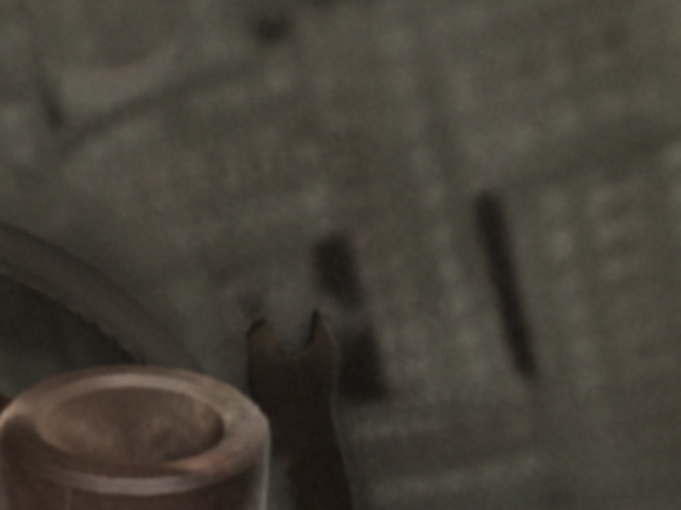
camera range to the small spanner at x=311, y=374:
20 centimeters
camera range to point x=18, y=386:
20 centimeters
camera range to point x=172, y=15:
18 centimeters
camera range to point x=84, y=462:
8 centimeters
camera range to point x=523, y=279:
20 centimeters
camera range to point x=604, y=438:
21 centimeters
